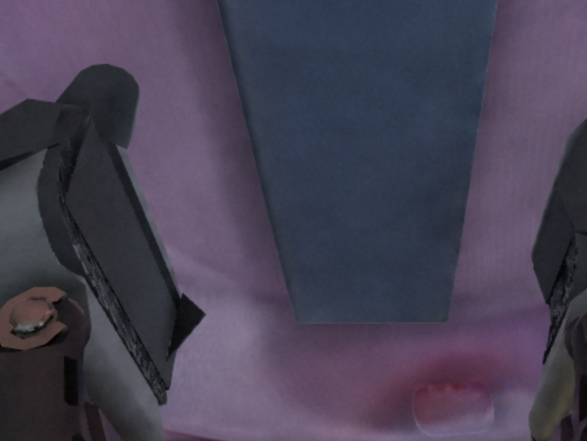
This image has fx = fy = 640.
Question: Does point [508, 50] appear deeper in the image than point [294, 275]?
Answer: no

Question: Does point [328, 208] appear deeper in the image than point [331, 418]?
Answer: no

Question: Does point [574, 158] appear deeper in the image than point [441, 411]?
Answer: no

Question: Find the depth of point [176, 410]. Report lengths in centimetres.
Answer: 21.1

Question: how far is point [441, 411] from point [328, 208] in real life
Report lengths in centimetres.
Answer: 9.4

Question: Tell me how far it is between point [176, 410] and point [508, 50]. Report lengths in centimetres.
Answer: 15.0

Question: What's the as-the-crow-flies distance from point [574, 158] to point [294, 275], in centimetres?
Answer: 8.4

